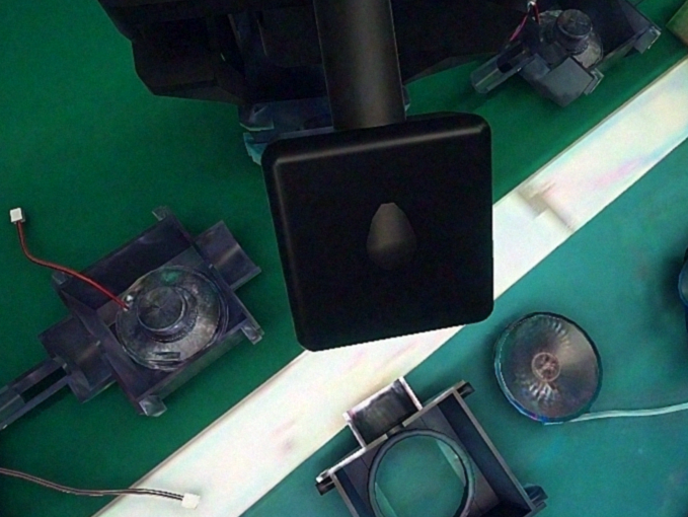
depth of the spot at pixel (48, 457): 20.0 cm
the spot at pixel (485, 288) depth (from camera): 9.2 cm
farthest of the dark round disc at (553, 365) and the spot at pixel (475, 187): The dark round disc at (553, 365)
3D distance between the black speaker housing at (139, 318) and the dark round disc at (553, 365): 17.9 cm
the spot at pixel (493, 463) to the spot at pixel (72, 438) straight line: 17.7 cm
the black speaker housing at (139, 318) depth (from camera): 19.8 cm
